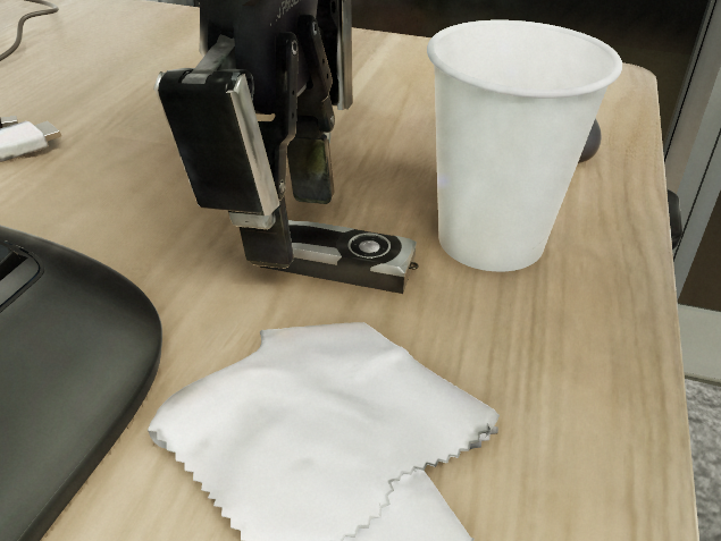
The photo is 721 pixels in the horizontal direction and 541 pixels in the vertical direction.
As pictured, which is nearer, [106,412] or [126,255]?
[106,412]

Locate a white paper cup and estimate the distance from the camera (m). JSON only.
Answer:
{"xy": [504, 78], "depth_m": 0.373}

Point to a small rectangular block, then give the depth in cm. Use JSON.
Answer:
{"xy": [320, 250], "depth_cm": 35.4}

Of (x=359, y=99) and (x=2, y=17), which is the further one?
(x=2, y=17)

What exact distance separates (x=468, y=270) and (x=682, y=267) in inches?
38.48

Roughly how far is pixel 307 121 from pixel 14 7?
0.488 meters

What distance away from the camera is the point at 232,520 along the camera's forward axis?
240 millimetres

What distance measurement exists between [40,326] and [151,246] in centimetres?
10.0

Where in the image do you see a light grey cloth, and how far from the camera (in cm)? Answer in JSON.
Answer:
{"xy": [332, 397], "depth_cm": 28.7}

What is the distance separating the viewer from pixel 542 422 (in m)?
0.290

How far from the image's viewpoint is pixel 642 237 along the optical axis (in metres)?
0.398

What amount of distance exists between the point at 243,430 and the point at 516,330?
0.451 ft

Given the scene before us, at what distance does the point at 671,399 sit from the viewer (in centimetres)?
30.1

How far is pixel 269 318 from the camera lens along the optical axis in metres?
0.337

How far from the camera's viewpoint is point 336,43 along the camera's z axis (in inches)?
13.79

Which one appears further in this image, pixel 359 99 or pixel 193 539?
pixel 359 99

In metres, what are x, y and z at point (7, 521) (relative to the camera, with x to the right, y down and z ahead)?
(-0.114, 0.081, 0.230)

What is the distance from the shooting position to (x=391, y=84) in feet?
1.837

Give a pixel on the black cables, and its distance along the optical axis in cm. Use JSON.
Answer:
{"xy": [3, 56], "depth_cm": 56.6}

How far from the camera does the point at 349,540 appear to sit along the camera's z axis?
0.791ft

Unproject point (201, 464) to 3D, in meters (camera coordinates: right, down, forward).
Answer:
(-0.058, 0.071, 0.259)
